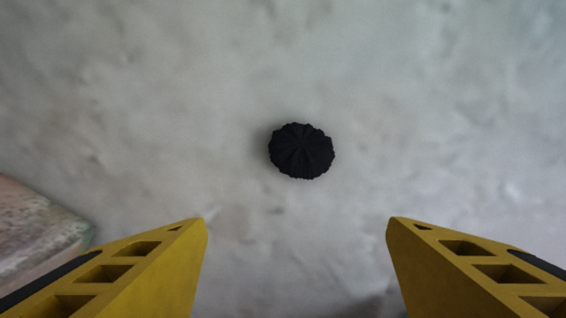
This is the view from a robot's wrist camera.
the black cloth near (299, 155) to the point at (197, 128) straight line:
4 inches
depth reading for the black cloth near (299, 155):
7 inches
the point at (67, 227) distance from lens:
7 inches
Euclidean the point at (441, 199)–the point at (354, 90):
5 inches
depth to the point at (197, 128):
7 inches
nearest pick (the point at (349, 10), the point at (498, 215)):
the point at (349, 10)
